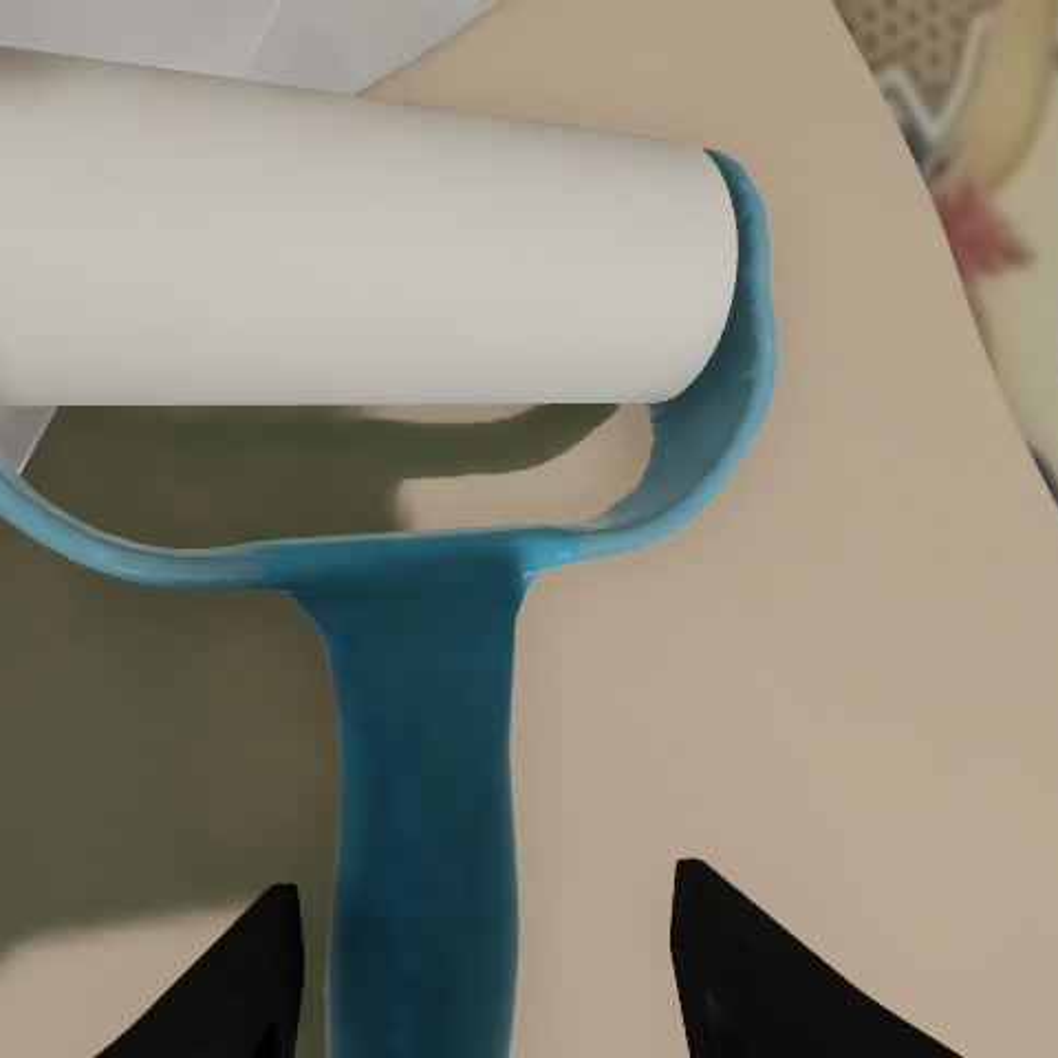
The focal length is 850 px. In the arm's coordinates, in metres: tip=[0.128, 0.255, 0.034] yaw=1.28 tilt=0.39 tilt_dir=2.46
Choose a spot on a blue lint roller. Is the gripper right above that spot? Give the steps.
Blue lint roller: pixel (358, 206)
Where the gripper would land: (465, 858)
Gap right in the picture: about -0.015 m
Gap up in the picture: about 0.084 m
Picture right, in the arm's axes = (cos(yaw), sin(yaw)) = (cos(1.28), sin(1.28)) = (0.287, 0.958)
Picture up, in the arm's axes = (-sin(yaw), cos(yaw)) = (-0.958, 0.287)
Move = gap right * picture right + gap up * picture up = -0.015 * (0.287, 0.958) + 0.084 * (-0.958, 0.287) = (-0.085, 0.010) m
Goal = tip + move = (0.128, 0.255) + (-0.085, 0.010) = (0.043, 0.265) m
Distance to move = sqrt((-0.085)^2 + 0.010^2) = 0.086 m
Lined up (within 0.02 m)? 0.086 >= 0.02, so no
